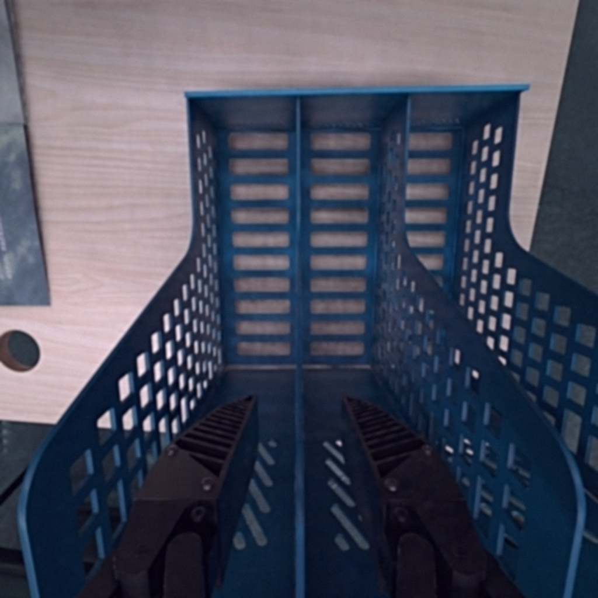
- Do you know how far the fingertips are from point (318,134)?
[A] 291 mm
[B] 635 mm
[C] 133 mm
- A
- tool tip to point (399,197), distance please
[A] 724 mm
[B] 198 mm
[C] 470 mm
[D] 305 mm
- B
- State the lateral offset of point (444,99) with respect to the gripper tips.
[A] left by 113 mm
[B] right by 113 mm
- B
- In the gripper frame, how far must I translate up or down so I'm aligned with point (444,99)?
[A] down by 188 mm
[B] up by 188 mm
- B
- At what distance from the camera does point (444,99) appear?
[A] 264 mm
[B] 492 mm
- A
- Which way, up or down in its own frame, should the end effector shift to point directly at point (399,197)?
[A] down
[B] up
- B
